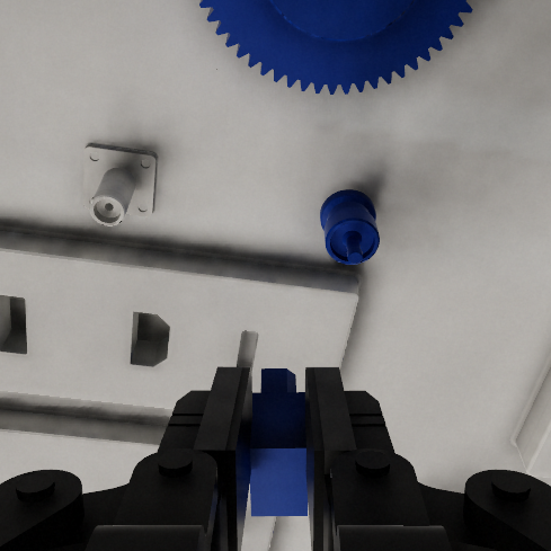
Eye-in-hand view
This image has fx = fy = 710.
Input: How far is the spot at pixel 516,474 from where the picture was taken (mm)? Reply in plain English.
Output: Close to 98 mm.
Input: 350 mm — is the spot at pixel 419,385 closer than that to the camera?
Output: yes
Input: Which one is more distant from the lens: the spot at pixel 481,407 or the spot at pixel 474,92? Reply in plain English.
Output: It's the spot at pixel 481,407.
Input: The spot at pixel 178,156: less than 80 mm from camera?
Output: no
